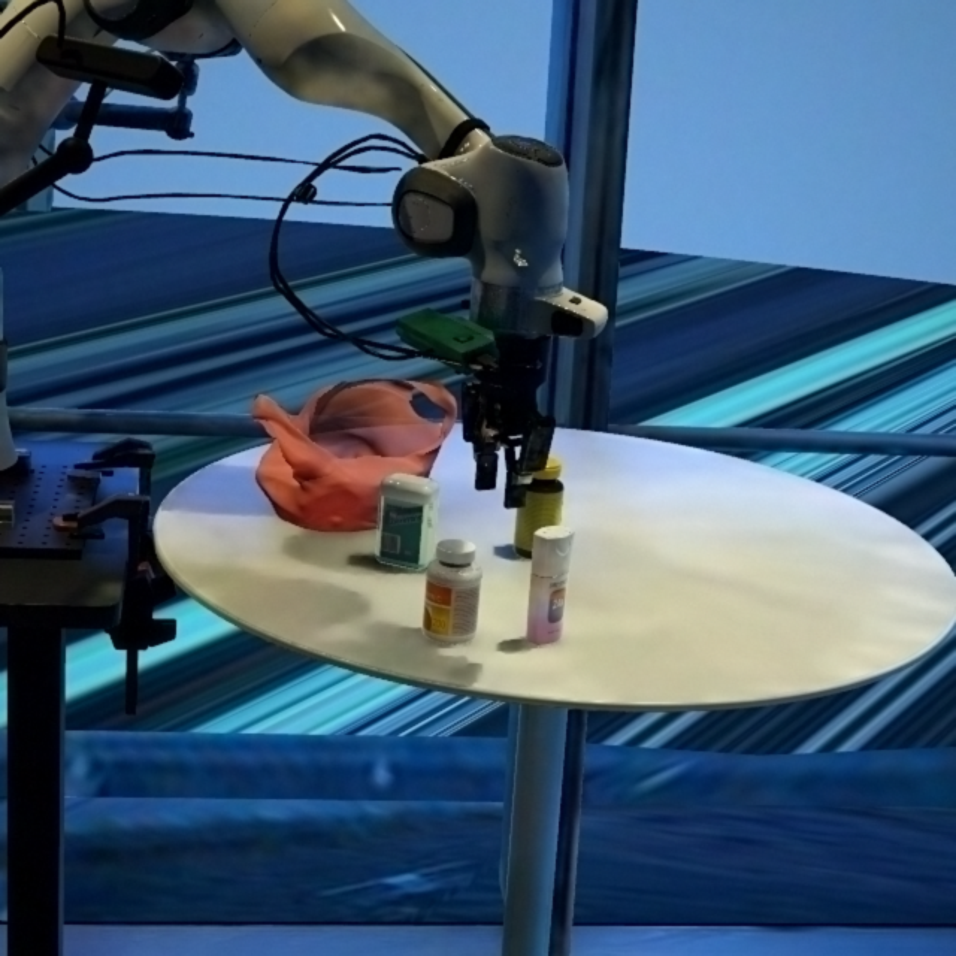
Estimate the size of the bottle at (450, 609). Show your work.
True size ≈ 8.0 cm
Edges: (448, 643), (454, 564)
Apparent size = √((454 − 448)² + (643 − 564)²) = 79 px
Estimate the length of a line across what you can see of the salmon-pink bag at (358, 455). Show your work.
True size ≈ 20.6 cm
Edges: (260, 462), (439, 450)
Apparent size = √((439 − 260)² + (462 − 450)²) = 179 px
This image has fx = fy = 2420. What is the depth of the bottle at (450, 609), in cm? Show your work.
Distance from the camera = focal length × true size / apparent size = 2420 × 8.0 / 79 = 245.1 cm
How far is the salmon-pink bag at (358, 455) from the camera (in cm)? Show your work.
Distance from the camera = focal length × true size / apparent size = 2420 × 20.6 / 179 = 278.5 cm
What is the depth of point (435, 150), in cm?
244.5
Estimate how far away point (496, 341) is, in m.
2.31
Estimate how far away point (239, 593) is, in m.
2.51
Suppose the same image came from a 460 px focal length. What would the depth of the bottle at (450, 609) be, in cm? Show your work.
Distance from the camera = focal length × true size / apparent size = 460 × 8.0 / 79 = 46.6 cm
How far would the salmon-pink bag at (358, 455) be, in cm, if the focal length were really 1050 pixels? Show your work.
Distance from the camera = focal length × true size / apparent size = 1050 × 20.6 / 179 = 120.8 cm
